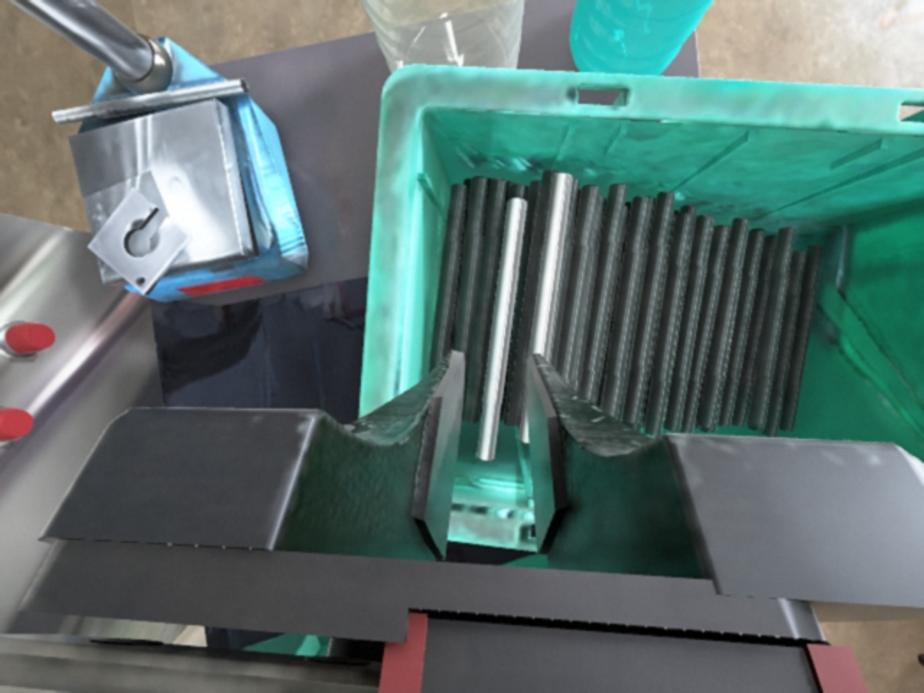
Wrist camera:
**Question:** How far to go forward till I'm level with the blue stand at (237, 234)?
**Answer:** 0.131 m ahead.

